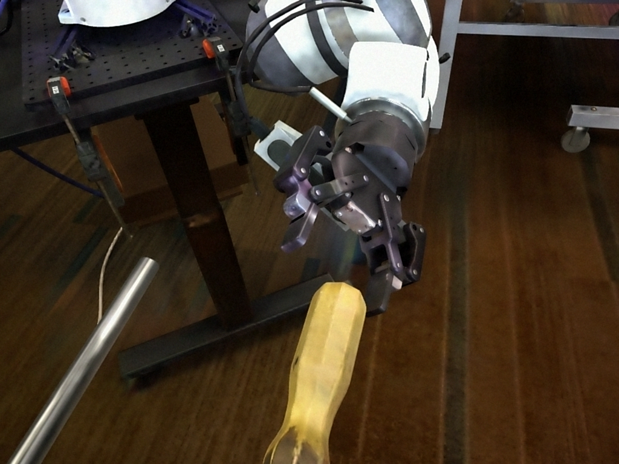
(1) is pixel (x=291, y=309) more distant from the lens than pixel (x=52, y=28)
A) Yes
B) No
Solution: A
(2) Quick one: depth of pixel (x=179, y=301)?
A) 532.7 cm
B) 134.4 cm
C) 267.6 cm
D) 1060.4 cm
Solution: B
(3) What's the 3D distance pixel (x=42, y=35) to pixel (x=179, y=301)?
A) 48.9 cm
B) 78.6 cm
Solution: B
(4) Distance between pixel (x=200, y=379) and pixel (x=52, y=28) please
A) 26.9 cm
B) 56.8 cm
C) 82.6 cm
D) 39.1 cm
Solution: C
